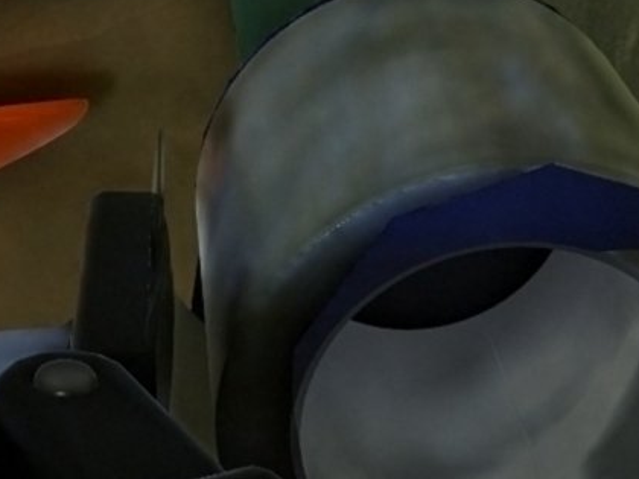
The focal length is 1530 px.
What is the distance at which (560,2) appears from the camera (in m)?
0.25

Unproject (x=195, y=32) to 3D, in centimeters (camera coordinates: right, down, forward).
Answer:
(-2.0, -3.4, 24.8)

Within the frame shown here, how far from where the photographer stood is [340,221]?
13.8 centimetres

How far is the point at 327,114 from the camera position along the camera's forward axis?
15.5 centimetres

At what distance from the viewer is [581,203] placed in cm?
13.8

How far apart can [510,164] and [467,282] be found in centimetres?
6.5

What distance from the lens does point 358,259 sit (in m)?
0.14

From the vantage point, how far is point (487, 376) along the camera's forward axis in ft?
0.63

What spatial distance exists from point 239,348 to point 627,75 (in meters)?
0.13

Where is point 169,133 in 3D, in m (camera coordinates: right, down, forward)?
(-0.025, -0.018, 0.256)

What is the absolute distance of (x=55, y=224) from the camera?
0.862 ft

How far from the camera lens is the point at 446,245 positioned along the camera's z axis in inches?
5.46

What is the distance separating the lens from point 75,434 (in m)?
0.11

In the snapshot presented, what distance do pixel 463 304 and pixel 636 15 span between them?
0.245 ft

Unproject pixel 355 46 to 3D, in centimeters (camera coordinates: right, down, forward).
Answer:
(0.4, -2.1, 16.5)
